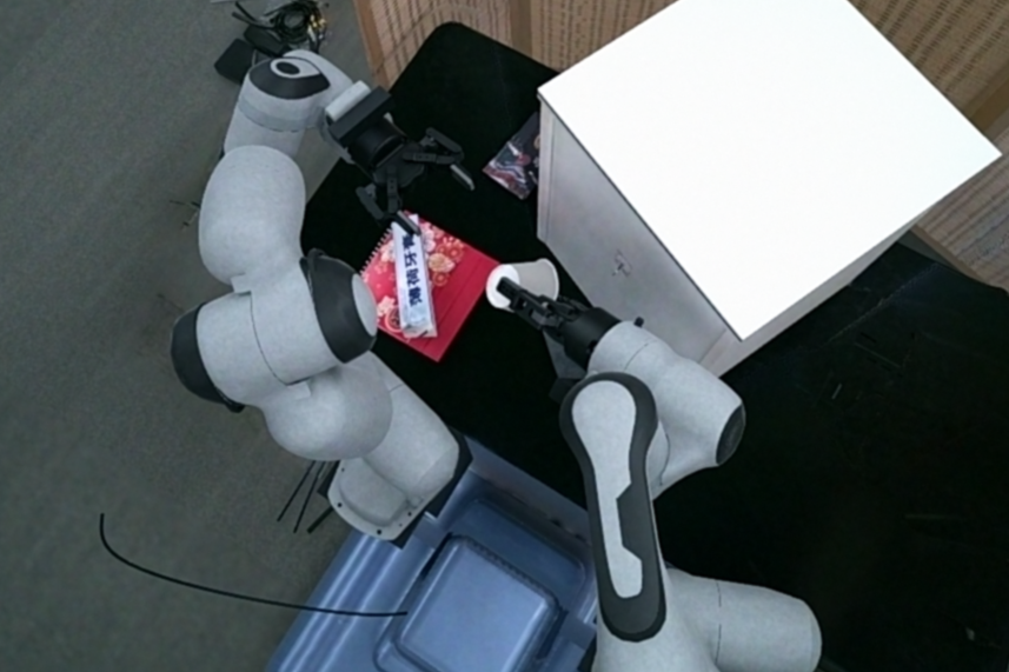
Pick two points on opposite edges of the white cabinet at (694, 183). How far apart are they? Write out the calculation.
Actual size: about 59.9 cm
Endpoints: (576, 283), (878, 31)
Size in pixels = sqrt((878 - 576)^2 + (283 - 31)^2) = 393 px
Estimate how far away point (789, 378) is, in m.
1.590
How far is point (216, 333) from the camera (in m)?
0.932
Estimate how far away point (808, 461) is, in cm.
154.0
